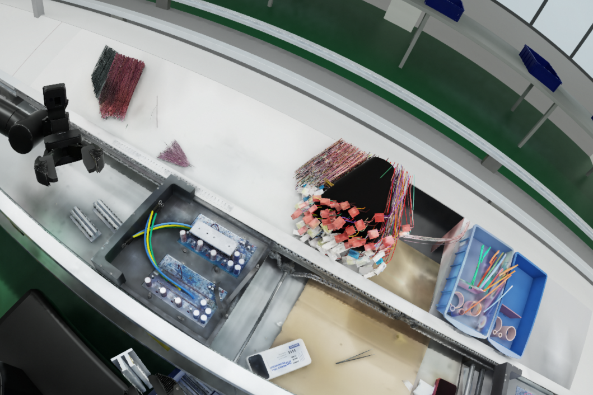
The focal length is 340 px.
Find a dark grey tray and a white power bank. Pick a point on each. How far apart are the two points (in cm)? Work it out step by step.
Dark grey tray: pixel (178, 205), depth ≈ 81.7 cm
White power bank: pixel (277, 360), depth ≈ 73.5 cm
Difference across the image ≈ 43.5 cm
Depth difference = 81.7 - 73.5 = 8.2 cm
Total distance = √(difference across the image² + depth difference²) = √(43.5² + 8.2²) = 44.3 cm
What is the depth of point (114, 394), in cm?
92.3
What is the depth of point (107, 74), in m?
0.98
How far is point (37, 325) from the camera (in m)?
0.97
